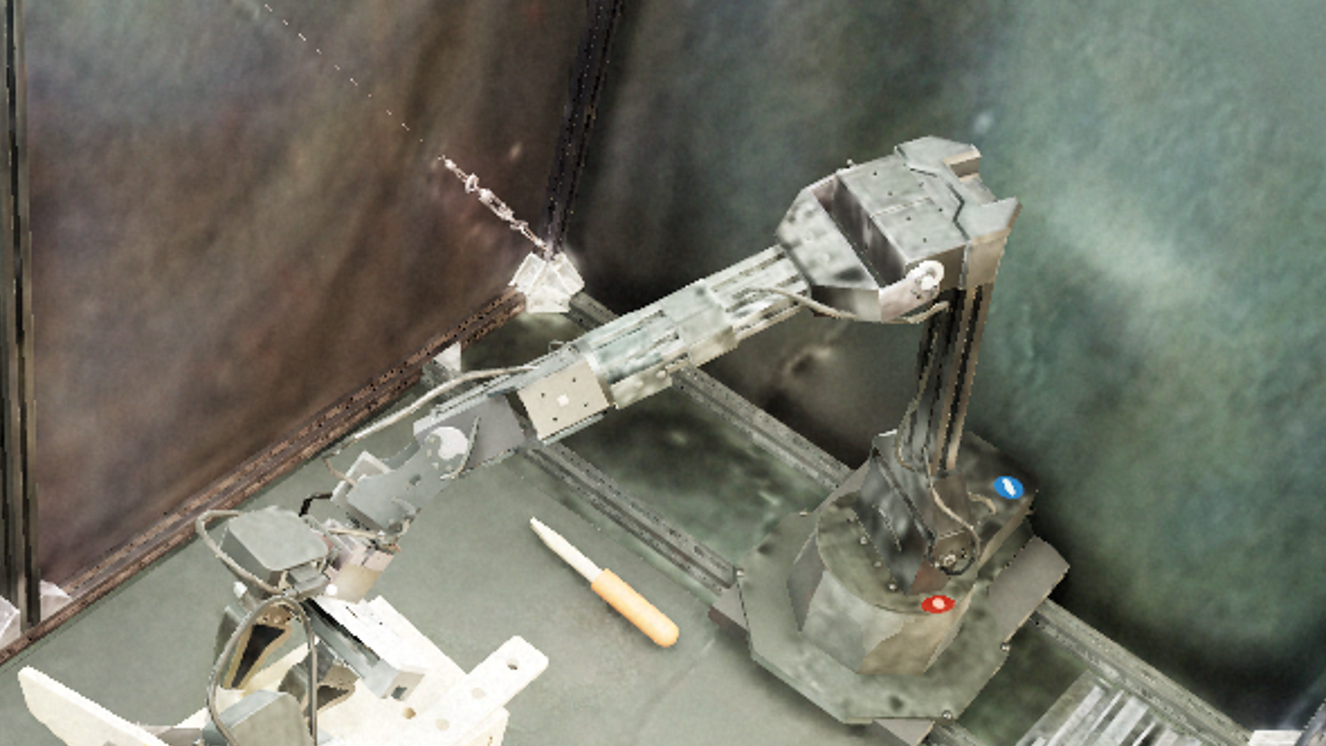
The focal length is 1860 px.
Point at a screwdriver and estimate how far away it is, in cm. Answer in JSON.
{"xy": [655, 619], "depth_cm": 142.9}
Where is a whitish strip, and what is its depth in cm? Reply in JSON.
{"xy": [486, 677], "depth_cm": 121.6}
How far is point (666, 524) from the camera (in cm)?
150.3
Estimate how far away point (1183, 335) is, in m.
1.362
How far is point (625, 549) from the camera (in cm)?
150.3
